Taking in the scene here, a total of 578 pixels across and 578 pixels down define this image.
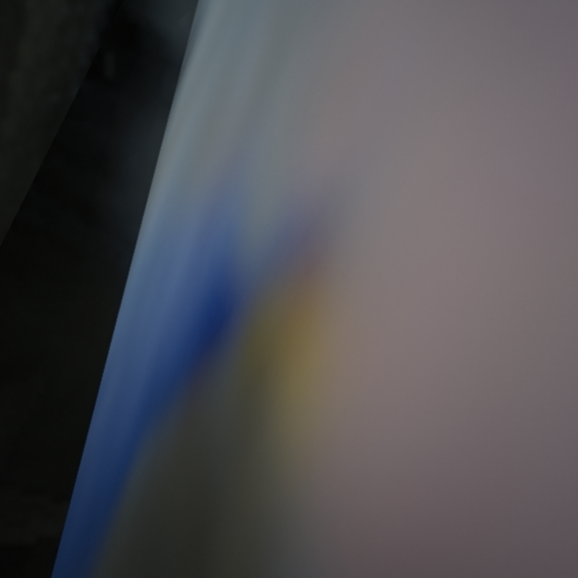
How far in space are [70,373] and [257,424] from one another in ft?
2.903

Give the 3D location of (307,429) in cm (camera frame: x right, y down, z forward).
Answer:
(0.9, 6.9, 29.3)

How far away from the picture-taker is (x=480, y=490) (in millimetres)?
178

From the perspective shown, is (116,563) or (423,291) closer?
(423,291)

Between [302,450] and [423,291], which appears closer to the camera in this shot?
[423,291]

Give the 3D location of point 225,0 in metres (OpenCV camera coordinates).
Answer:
(-0.156, -0.704, 1.434)

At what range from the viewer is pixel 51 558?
3.032ft

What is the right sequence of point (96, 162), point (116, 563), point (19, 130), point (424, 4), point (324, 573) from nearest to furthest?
1. point (324, 573)
2. point (424, 4)
3. point (116, 563)
4. point (19, 130)
5. point (96, 162)

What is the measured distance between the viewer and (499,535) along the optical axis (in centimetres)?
16.6

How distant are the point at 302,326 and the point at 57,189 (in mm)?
1264

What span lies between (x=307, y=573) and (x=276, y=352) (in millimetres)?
141

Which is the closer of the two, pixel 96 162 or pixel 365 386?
pixel 365 386

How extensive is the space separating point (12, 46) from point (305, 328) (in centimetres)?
57.5

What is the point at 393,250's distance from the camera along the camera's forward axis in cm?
27.3

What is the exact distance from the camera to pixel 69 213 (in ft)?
4.607

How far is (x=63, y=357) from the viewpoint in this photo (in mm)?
1154

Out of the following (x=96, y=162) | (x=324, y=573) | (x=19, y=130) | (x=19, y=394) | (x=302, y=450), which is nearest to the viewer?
(x=324, y=573)

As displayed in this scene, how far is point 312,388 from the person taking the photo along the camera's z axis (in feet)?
0.992

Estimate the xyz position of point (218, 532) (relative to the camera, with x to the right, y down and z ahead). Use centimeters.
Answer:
(-4.2, 14.5, 35.5)

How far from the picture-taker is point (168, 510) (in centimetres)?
46.3

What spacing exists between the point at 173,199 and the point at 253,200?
1.874 feet

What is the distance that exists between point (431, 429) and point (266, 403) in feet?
0.524

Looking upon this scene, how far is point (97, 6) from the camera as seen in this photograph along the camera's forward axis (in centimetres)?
142.9
